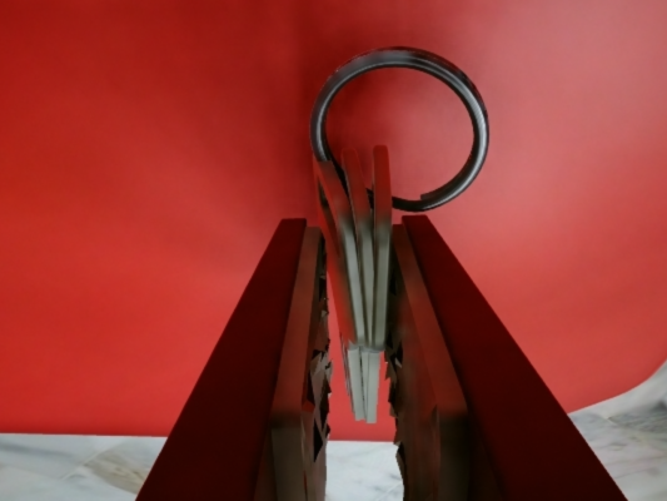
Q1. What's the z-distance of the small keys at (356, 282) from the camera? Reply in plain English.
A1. 5.6cm from the camera.

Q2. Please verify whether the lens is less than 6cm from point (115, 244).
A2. No.

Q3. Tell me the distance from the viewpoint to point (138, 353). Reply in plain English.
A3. 11.1cm.

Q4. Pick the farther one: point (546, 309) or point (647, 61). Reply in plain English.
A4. It's point (546, 309).

